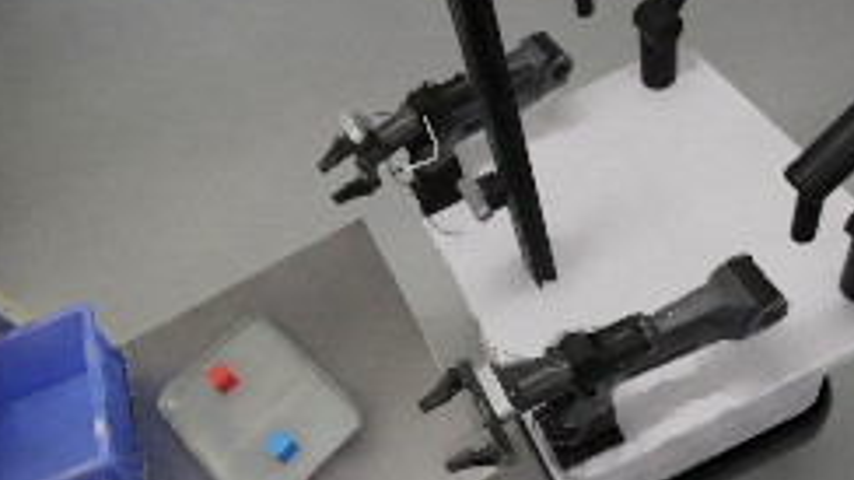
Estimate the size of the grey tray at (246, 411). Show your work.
Real size ≈ 25.9 cm
Opposite edges: (203, 469), (311, 360)
Size in the image = sqrt((311 - 203)^2 + (469 - 360)^2) = 153 px
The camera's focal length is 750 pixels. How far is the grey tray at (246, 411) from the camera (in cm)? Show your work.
Depth = focal length * real size / size in the image = 750 * 25.9 / 153 = 127.0 cm
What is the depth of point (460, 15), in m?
0.882
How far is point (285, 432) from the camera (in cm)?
127.9
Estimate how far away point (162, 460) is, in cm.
132.0
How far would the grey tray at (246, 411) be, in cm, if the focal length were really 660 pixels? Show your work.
Depth = focal length * real size / size in the image = 660 * 25.9 / 153 = 111.7 cm
